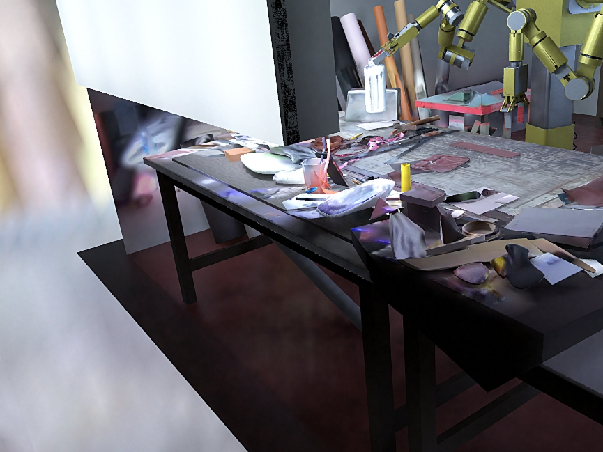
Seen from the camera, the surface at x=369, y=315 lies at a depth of 1.61m.
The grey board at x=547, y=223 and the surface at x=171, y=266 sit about 2.39m from each other.
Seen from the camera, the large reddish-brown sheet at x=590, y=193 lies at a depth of 1.76m.
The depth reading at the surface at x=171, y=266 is 3.50m.
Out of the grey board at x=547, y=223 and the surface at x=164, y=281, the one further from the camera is the surface at x=164, y=281.
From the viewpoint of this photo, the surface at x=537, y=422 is 2.00m away.
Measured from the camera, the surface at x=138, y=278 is 3.40m away.
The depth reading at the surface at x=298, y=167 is 2.21m.
